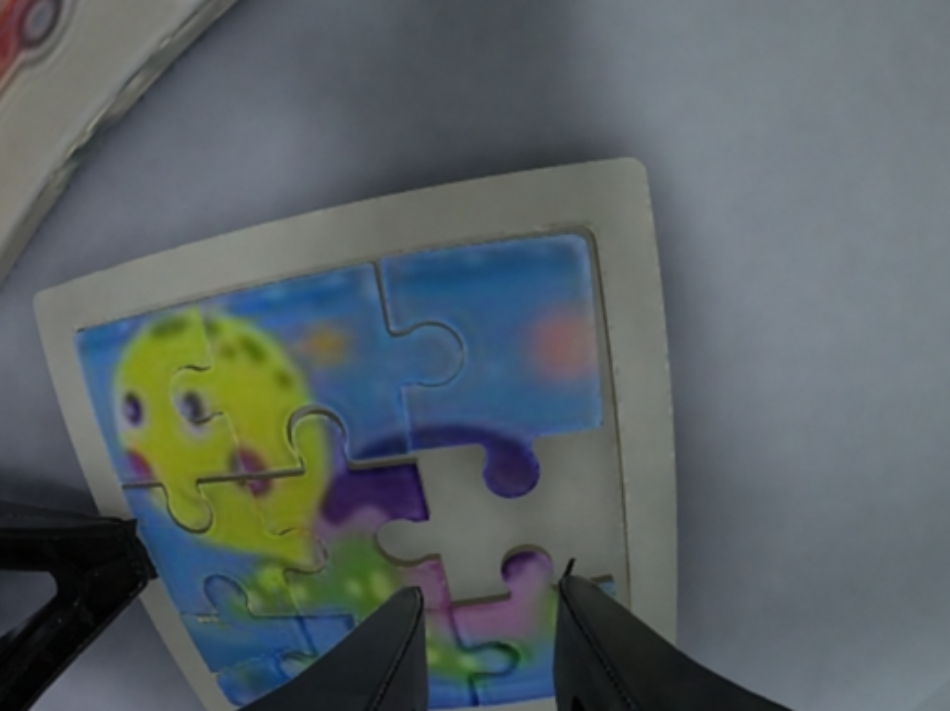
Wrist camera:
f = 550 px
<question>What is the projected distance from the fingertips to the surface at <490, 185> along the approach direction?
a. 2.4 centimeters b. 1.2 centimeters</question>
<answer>b.</answer>
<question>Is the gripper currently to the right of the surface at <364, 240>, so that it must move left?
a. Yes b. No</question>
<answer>a.</answer>
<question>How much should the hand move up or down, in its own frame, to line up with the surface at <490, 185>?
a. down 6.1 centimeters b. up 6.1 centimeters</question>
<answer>b.</answer>
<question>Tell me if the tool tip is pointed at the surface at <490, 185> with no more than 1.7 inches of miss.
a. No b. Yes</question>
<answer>a.</answer>
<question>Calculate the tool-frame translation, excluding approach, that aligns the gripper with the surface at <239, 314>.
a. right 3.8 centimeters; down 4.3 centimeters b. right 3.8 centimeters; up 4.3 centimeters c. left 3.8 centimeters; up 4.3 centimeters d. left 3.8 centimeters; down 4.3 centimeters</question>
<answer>c.</answer>
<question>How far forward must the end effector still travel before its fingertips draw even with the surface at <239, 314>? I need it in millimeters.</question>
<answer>12 millimeters</answer>
